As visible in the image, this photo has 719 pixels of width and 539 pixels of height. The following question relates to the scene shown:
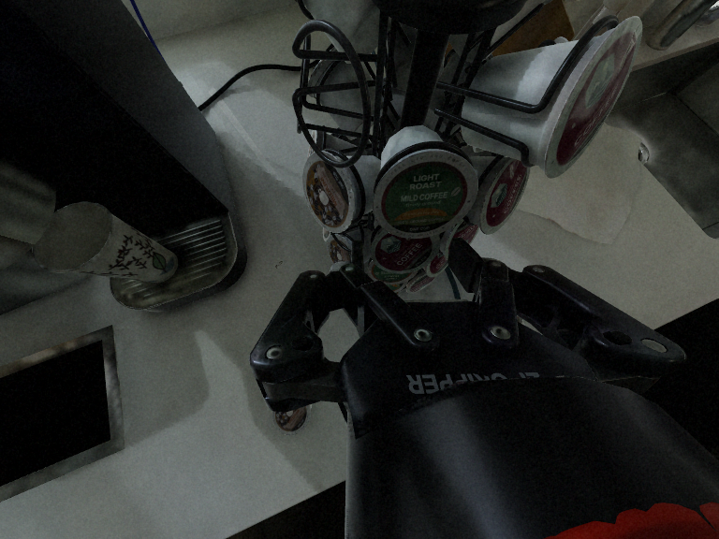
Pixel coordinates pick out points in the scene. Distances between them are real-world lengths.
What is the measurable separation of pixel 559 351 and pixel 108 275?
43.1 centimetres

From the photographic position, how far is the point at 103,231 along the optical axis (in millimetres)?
305

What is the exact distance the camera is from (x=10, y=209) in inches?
7.24

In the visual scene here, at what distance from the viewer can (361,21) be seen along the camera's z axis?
4.59 inches

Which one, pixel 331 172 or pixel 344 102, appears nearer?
pixel 331 172

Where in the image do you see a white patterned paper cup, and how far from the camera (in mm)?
[94, 252], 304 mm

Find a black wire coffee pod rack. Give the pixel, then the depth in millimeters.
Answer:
[462,17], 80 millimeters

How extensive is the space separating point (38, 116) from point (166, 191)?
11.9 cm

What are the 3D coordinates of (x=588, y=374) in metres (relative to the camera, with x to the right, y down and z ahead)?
(0.069, 0.032, 0.070)

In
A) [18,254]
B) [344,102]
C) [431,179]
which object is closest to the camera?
[431,179]

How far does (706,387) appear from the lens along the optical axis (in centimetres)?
112.3

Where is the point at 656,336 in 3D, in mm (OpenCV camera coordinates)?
(101, 23, 78)

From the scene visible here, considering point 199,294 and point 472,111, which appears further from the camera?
point 199,294

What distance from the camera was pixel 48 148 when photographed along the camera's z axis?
0.224 meters

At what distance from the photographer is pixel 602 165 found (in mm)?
463

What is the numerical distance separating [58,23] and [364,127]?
295 millimetres

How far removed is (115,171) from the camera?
270 millimetres

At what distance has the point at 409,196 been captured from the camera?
0.362 feet

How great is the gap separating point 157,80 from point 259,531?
153.8 centimetres
